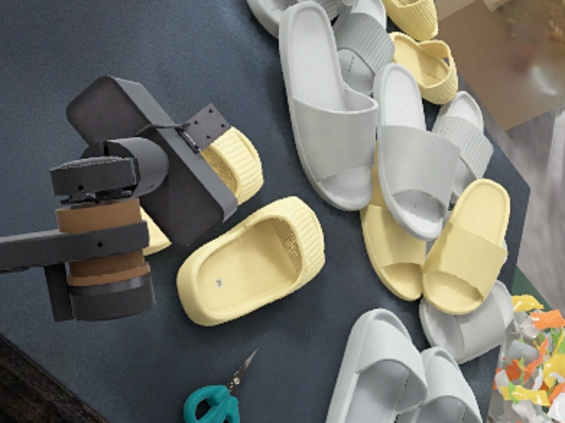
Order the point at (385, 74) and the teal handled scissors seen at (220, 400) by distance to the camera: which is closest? The teal handled scissors seen at (220, 400).
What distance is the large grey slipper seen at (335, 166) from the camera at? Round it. 4 ft.
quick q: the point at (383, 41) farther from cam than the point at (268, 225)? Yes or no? Yes.
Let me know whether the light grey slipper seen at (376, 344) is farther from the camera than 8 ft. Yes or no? No.
